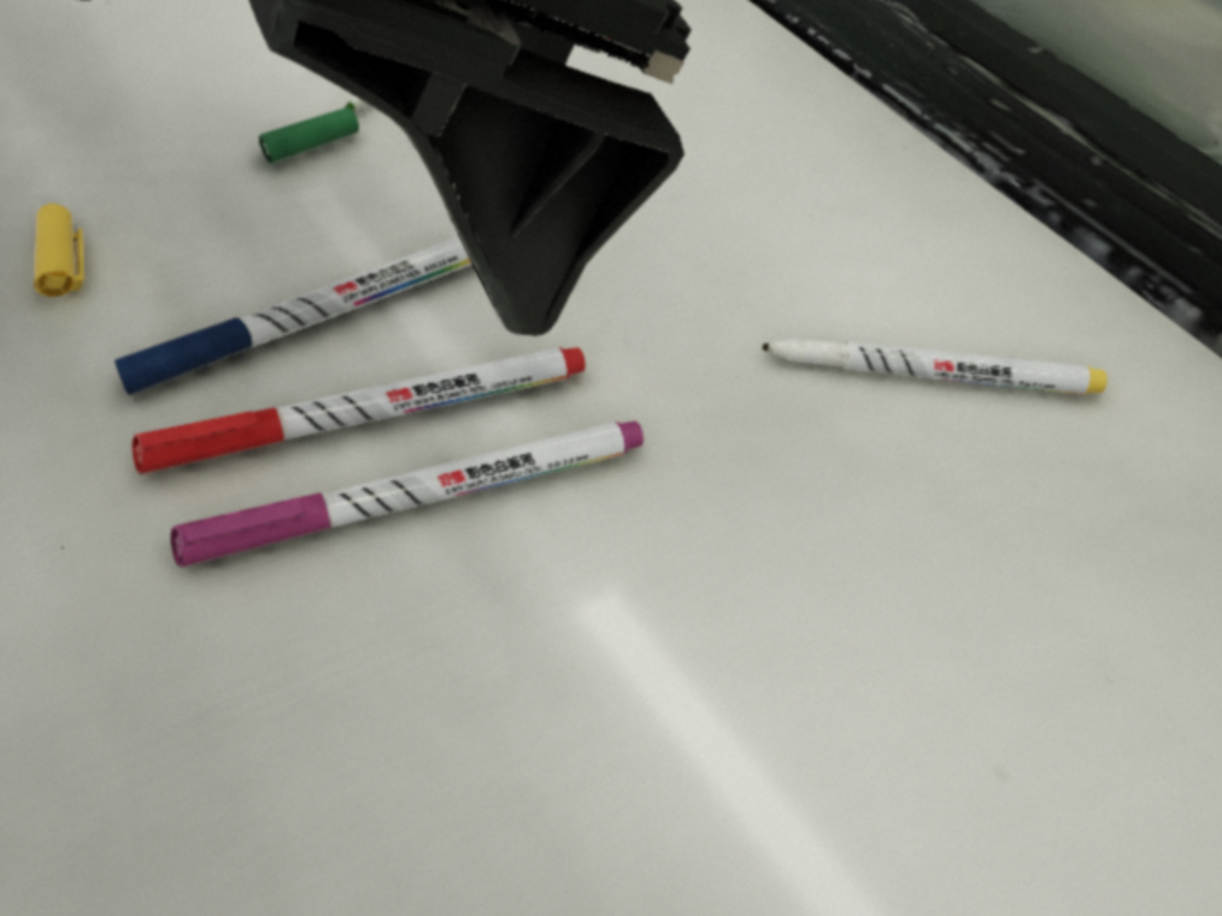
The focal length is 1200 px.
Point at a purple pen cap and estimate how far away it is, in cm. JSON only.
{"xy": [243, 527], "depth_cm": 33.4}
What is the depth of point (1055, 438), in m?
0.44
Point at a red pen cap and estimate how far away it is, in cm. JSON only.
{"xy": [217, 431], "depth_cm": 35.7}
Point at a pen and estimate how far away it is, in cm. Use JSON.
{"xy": [373, 504], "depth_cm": 35.3}
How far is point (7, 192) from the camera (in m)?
0.44
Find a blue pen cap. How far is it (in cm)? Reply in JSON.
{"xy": [176, 358], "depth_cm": 38.0}
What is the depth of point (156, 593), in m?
0.33
